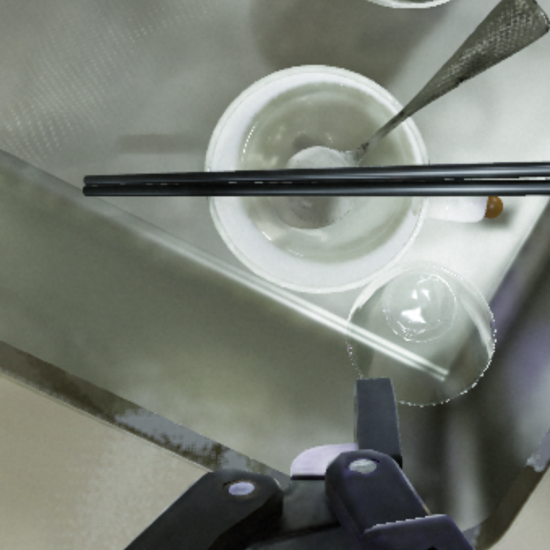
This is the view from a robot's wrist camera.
the black utensil at (341,190) z-depth:
36.1 centimeters
distance from camera to the small glass at (419,352):
43.4 centimeters
depth of the chopstick at (510,172):
34.5 centimeters
the surface at (21,365) camera range:
31.3 centimeters
